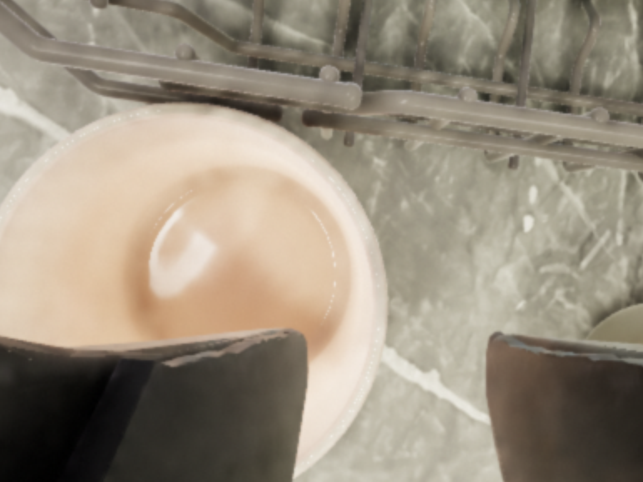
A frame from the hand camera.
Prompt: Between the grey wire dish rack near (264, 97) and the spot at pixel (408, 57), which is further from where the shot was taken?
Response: The spot at pixel (408, 57), by depth.

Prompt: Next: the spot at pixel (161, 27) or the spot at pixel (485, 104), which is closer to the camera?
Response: The spot at pixel (485, 104) is nearer.

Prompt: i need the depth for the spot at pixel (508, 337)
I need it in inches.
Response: Roughly 3.5 in.

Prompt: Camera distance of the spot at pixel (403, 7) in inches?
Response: I'd say 8.8 in.

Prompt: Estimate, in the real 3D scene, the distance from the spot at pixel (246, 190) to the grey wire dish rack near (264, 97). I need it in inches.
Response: About 3.3 in.

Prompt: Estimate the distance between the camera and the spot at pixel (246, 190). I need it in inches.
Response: Maybe 8.6 in.

